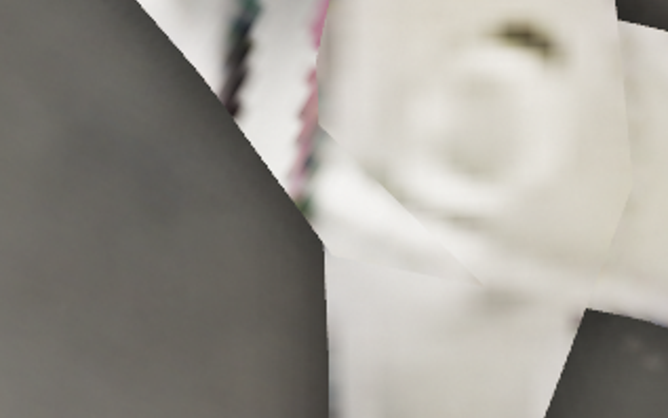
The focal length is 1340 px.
Q: What's the z-distance of the slip joint pliers at [557, 119] from the camera (cm)? Number only.
A: 10.1
Q: Report the depth value at the point at [315, 138]. Give it in cm. Number only.
A: 10.2
Q: Measure how far the point at [595, 262] and the slip joint pliers at [557, 119] are from each other. Give it in cm. Number only.
A: 1.1
Q: Estimate the true distance between the point at [424, 102] and the point at [639, 51]. Give it in cm. Number only.
A: 1.7
Q: how far away is the point at [315, 138] from the point at [502, 402]
Give it in cm. Number only.
A: 2.5
